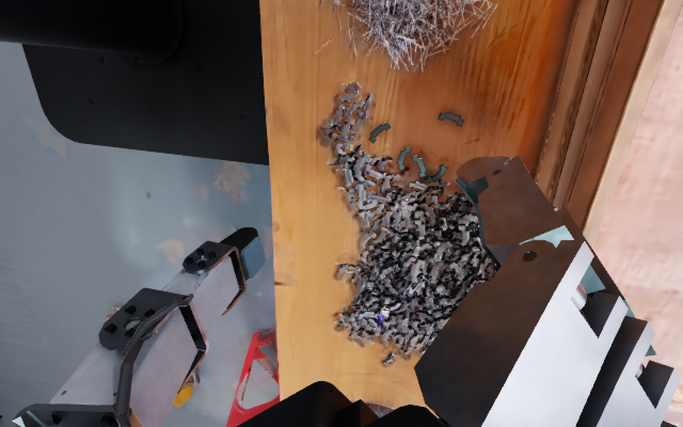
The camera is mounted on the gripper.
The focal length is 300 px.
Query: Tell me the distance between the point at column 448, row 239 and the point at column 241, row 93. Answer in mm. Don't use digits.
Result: five hundred thirty-eight millimetres
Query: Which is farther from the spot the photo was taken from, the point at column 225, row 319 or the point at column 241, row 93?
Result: the point at column 225, row 319
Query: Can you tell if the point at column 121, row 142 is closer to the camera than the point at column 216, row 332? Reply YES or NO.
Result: YES
